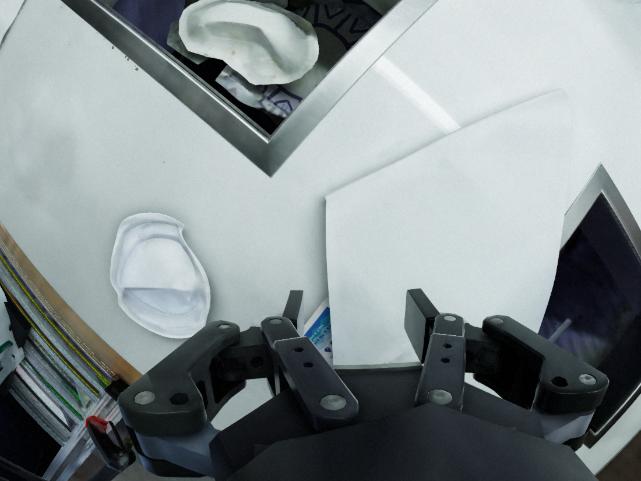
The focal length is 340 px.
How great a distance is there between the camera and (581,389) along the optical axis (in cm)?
6.9

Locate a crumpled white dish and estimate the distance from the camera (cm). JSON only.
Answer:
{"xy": [271, 46], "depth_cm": 32.8}

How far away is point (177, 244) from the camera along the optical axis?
229 millimetres

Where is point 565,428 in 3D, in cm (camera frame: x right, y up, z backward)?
(6.8, -5.3, -6.9)

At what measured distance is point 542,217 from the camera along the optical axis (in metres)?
0.215

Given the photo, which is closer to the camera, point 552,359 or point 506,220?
point 552,359

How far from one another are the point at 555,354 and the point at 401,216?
0.135m

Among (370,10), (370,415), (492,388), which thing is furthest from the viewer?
(370,10)

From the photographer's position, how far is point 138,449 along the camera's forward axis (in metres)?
0.077

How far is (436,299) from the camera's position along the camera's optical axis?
0.226m

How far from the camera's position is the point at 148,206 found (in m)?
0.226

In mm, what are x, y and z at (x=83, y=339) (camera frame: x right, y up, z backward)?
(-314, -132, -368)

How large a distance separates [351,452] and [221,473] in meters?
0.040

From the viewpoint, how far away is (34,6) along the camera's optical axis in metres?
0.189

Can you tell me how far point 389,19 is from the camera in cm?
19.4

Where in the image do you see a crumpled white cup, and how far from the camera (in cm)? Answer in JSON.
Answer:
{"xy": [177, 277], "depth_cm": 22.0}

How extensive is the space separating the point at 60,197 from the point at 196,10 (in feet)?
0.871

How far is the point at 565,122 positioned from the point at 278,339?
0.242 m

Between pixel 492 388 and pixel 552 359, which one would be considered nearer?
pixel 552 359
